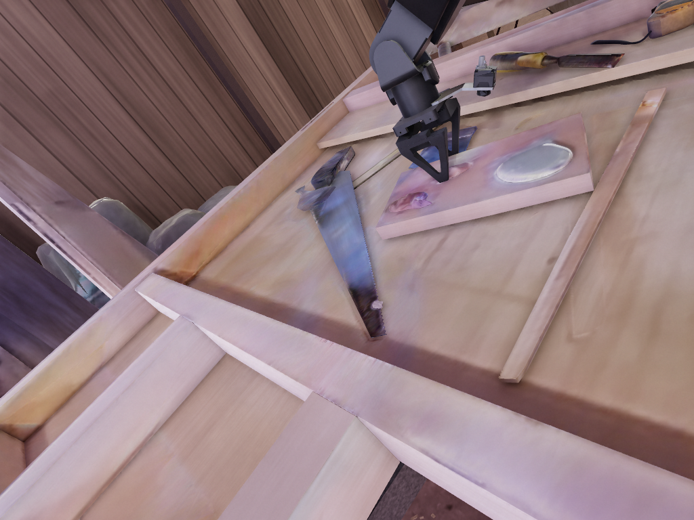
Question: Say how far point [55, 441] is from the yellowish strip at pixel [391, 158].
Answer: 70.7 cm

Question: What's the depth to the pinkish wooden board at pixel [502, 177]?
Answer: 49.5 cm

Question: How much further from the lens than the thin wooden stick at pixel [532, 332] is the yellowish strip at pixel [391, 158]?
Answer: 46.7 cm

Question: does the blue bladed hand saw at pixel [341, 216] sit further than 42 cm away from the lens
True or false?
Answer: True

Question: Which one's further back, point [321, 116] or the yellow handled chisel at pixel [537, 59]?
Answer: Point [321, 116]

